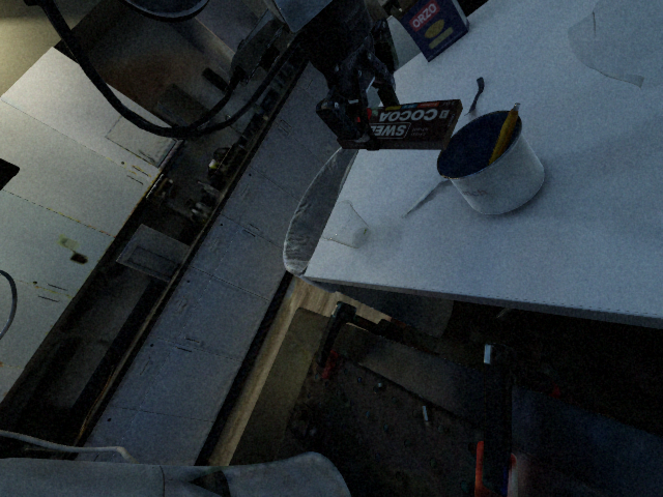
The camera sees the clear plastic container at (333, 228) at a depth of 568 mm.
The camera sees the brown candy box at (406, 129) at a depth of 336 mm.
The camera sees the spot at (90, 450) at a depth of 348 mm.
The camera sees the spot at (656, 284) at a depth of 213 mm.
The camera sees the spot at (401, 156) at a depth of 598 mm.
The camera sees the spot at (639, 220) at a depth of 239 mm.
From the lens, the spot at (282, 201) is about 2262 mm away.
In camera coordinates, the spot at (295, 393) has a depth of 398 mm.
